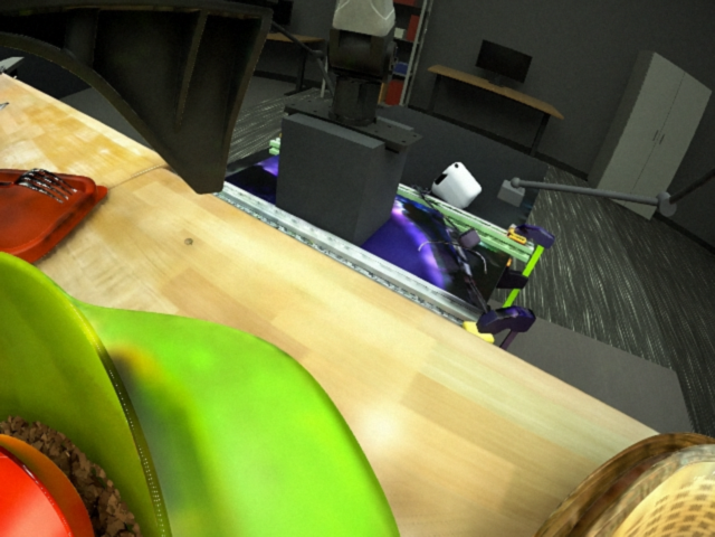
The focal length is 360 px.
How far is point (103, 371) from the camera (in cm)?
8.1
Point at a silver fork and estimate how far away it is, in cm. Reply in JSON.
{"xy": [37, 170], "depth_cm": 21.2}
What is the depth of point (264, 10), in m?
0.095
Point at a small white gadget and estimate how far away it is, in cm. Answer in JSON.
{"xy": [456, 181], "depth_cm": 69.3}
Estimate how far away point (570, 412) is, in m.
0.174
